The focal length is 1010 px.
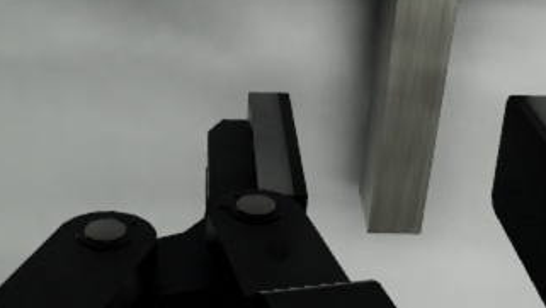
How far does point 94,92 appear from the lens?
8.15 inches

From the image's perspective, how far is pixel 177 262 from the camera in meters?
0.123

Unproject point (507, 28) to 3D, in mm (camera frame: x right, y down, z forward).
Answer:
(46, -25, 204)

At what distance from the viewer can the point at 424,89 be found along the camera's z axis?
7.54 inches

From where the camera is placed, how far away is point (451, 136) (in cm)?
21.7

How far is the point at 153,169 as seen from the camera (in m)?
0.218

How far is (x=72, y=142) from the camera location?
21.3cm

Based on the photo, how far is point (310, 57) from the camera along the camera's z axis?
0.672 ft

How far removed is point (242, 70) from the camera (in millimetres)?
206

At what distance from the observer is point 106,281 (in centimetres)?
10.9

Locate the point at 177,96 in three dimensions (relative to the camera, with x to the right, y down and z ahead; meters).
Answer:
(-0.020, -0.012, 0.208)
